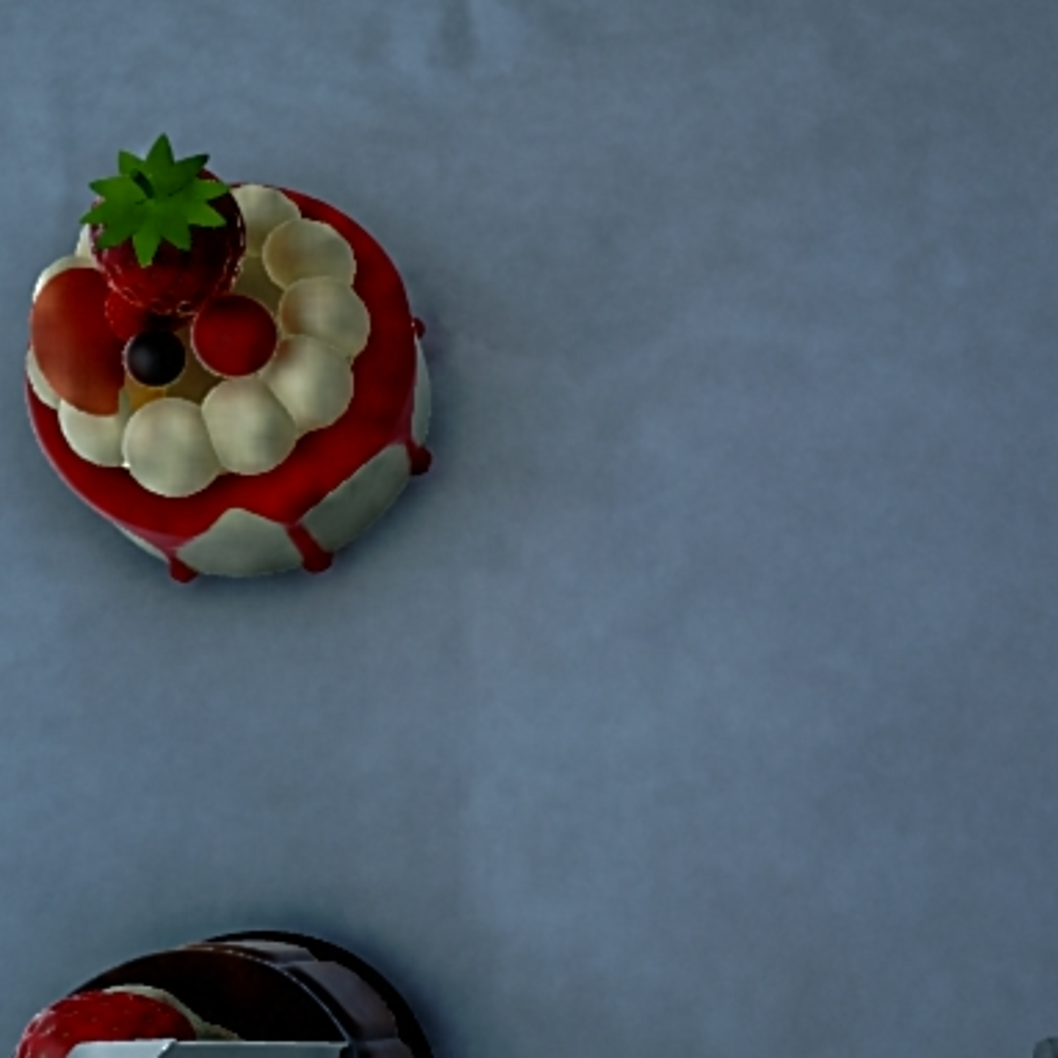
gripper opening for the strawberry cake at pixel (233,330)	7 centimetres
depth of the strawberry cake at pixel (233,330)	23 centimetres
